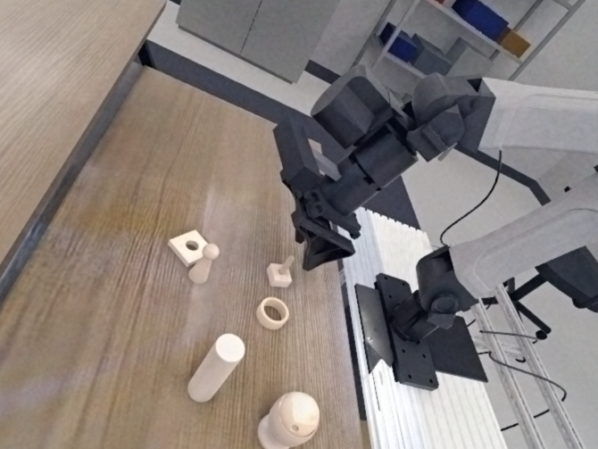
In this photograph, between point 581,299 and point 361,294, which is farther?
point 581,299

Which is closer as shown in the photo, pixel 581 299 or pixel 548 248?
pixel 548 248

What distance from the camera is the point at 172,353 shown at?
42.8cm

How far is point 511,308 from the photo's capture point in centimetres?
86.7

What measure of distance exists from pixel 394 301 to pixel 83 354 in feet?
1.487

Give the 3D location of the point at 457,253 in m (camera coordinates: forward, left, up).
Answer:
(0.530, -0.217, -0.040)

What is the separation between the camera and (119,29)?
56.9 centimetres

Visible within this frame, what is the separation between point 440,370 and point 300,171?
1.401ft

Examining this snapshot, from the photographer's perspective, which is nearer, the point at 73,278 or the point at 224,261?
the point at 73,278

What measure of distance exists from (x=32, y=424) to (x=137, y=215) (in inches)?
10.67

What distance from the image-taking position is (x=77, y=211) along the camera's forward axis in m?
0.495

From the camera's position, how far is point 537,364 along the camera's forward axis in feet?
2.488

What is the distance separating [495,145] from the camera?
0.387m

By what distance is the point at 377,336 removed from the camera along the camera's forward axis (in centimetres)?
59.4

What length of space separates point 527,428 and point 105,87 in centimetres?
80.3

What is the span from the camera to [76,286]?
42.9 centimetres

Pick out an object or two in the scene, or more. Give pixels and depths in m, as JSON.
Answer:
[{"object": "light wooden ring", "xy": [264, 320], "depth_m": 0.500}, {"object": "light wooden peg doll", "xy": [208, 256], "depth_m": 0.475}, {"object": "light cylinder", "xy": [212, 367], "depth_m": 0.364}, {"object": "light square block", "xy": [276, 282], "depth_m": 0.555}, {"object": "light wooden egg cup", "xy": [274, 444], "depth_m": 0.402}]

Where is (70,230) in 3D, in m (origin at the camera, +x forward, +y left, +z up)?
(0.473, 0.268, -0.008)
